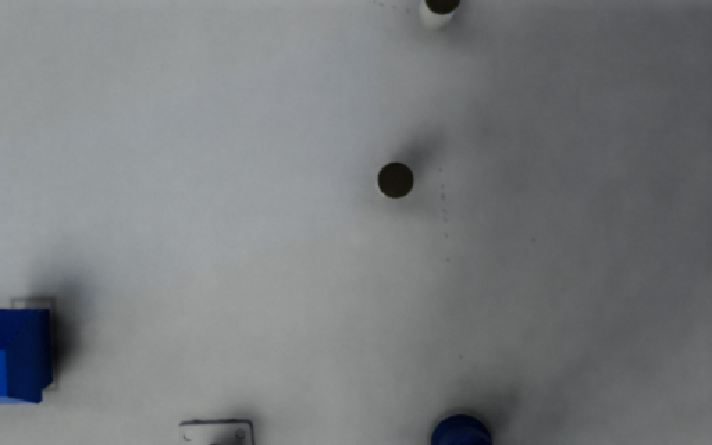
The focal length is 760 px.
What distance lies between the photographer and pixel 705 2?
175 mm

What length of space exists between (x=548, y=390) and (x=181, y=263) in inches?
3.59

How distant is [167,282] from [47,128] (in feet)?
0.15

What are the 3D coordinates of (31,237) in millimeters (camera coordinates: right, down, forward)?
(-76, 3, 177)

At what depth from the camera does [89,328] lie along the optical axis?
0.585 feet

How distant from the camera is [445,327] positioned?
17.8 centimetres

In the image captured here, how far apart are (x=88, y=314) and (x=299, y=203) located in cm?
5.6

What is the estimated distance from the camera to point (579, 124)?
0.579 feet

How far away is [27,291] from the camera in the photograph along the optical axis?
178 mm

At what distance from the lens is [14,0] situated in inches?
6.89

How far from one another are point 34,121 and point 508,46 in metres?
0.11

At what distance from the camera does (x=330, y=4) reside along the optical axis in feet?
0.57

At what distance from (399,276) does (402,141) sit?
0.03m

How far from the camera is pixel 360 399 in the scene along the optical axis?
0.587ft

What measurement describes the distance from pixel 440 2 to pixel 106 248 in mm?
94

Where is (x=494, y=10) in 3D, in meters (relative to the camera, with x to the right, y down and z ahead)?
(0.032, -0.049, 0.175)

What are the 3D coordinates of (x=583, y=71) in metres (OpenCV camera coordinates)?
(0.053, -0.035, 0.176)

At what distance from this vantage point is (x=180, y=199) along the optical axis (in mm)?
177
